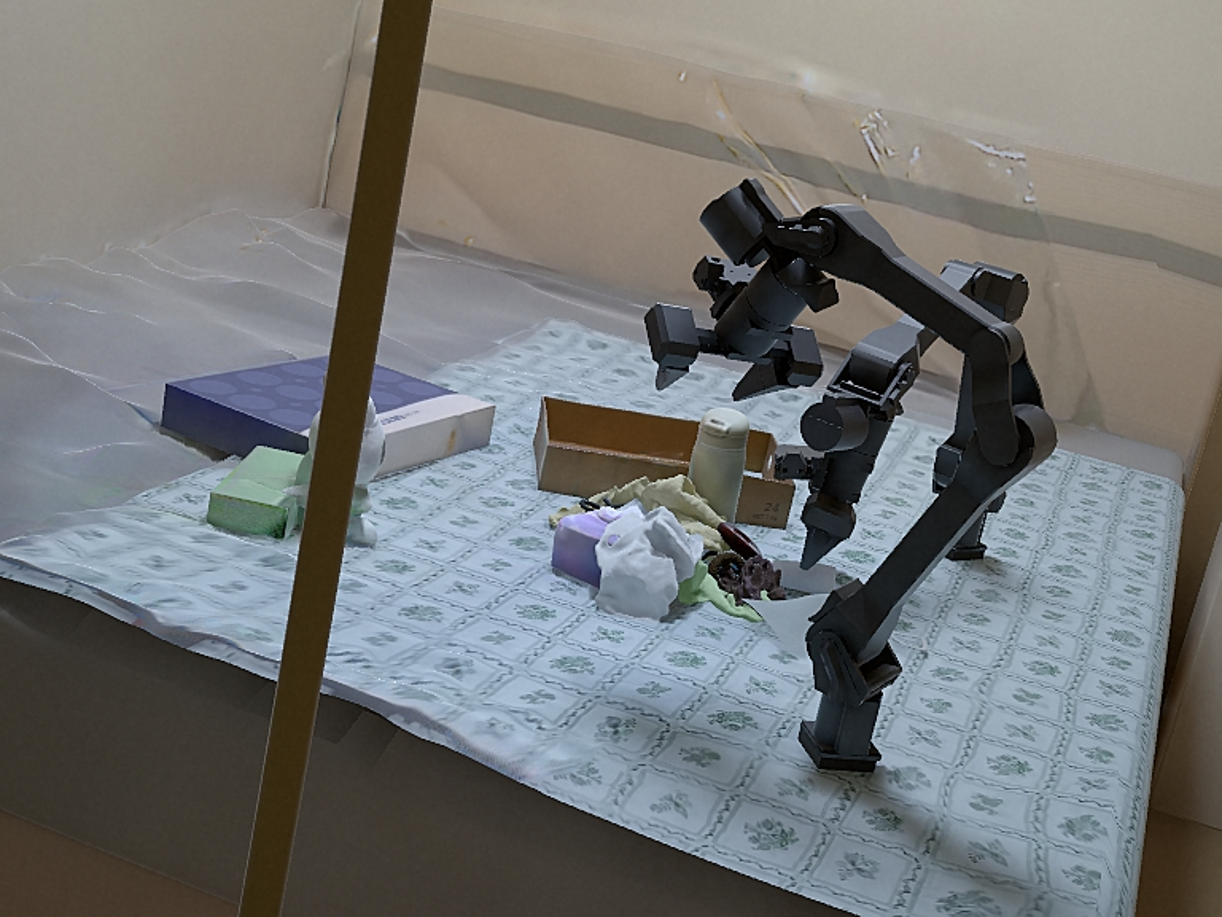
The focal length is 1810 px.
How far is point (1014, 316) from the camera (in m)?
2.280
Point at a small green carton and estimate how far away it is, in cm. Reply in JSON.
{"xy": [233, 508], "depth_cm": 201.4}
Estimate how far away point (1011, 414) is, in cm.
157.8
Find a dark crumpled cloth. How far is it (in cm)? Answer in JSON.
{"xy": [759, 572], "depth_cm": 210.5}
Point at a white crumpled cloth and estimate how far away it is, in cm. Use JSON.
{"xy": [630, 561], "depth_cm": 200.7}
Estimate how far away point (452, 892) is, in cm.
164.2
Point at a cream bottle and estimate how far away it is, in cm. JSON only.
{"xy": [716, 476], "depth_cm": 221.7}
